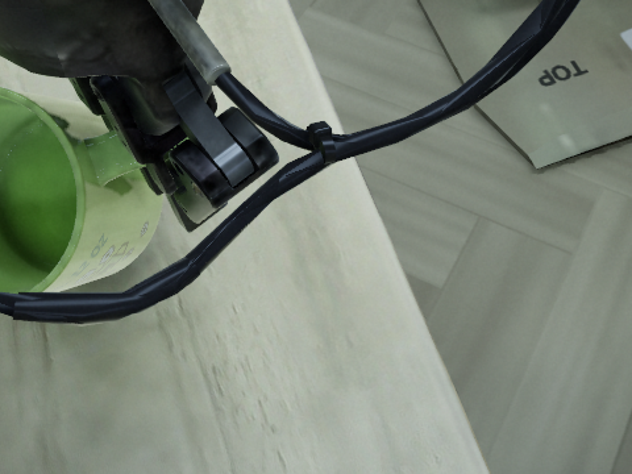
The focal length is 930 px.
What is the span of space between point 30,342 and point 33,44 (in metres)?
0.201

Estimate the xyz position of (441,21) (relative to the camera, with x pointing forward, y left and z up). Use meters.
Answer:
(1.581, -0.213, 0.365)

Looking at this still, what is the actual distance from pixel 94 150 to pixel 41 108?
0.025 meters

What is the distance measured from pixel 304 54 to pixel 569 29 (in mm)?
1157

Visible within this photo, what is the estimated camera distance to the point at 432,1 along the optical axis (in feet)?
5.280

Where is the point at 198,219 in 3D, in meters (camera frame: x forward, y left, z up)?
(0.325, 0.041, 0.006)

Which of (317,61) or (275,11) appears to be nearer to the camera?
(275,11)

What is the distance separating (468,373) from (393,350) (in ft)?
2.628

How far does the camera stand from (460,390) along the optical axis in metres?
1.188

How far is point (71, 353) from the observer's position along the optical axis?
0.419 metres

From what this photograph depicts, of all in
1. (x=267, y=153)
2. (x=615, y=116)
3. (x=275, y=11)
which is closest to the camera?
(x=267, y=153)

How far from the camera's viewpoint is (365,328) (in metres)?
0.434

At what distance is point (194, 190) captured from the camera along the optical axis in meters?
0.290

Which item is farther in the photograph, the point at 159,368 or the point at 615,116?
the point at 615,116

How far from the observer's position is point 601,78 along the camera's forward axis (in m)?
1.517

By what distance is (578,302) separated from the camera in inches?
50.19

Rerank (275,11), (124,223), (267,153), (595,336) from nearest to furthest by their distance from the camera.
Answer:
(267,153)
(124,223)
(275,11)
(595,336)

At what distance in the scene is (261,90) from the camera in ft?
1.711

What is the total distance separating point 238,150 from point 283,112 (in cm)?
22.8

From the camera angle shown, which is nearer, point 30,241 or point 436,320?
point 30,241

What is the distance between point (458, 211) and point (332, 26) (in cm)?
42.7

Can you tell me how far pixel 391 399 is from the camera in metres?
0.413

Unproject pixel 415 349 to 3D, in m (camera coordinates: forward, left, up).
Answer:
(0.429, -0.046, -0.052)
